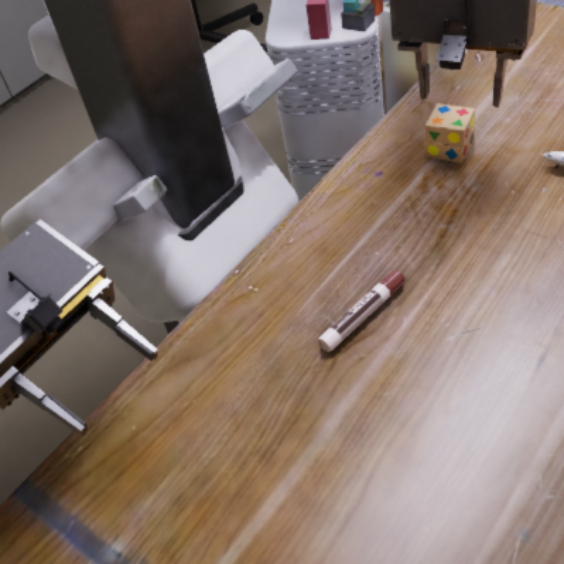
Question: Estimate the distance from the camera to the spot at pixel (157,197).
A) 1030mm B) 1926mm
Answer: A)

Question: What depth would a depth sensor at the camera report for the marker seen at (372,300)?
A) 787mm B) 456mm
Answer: A)

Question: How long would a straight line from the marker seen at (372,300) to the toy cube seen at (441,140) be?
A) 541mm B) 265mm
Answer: B)

